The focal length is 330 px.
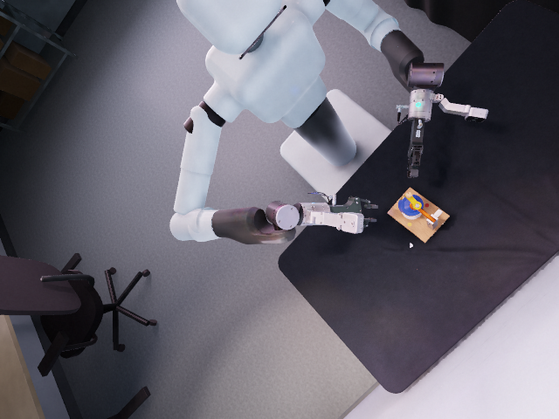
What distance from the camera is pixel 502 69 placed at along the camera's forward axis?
1.047 m

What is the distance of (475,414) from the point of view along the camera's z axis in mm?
544

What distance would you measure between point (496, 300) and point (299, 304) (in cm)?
117.9

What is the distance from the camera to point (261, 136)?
2.273m

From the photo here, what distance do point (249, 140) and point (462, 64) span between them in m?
1.462

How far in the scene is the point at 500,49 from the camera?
41.68 inches

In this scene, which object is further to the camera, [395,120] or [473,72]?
[395,120]

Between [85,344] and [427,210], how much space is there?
201.7 cm

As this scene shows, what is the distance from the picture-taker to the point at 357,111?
5.648ft

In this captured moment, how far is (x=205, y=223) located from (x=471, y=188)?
81.8cm

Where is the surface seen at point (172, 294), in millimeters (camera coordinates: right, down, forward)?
(-774, 616, 2389)

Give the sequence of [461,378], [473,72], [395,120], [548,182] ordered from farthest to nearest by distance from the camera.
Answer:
[395,120] > [473,72] > [548,182] > [461,378]

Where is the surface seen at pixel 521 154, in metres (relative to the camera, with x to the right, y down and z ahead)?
(0.727, -0.166, 0.991)

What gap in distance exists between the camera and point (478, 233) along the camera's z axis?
100.7cm

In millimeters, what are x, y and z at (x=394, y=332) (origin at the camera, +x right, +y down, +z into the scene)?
(370, 395, 1063)

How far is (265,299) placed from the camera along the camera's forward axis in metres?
2.077

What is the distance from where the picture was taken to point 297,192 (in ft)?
6.874

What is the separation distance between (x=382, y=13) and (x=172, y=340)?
228.2 cm

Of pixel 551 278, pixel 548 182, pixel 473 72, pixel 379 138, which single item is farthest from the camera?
pixel 379 138

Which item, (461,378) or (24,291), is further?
(24,291)

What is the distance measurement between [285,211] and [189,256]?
178.5 centimetres

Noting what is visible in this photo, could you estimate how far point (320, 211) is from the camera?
77.8cm

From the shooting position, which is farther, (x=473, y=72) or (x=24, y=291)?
(x=24, y=291)
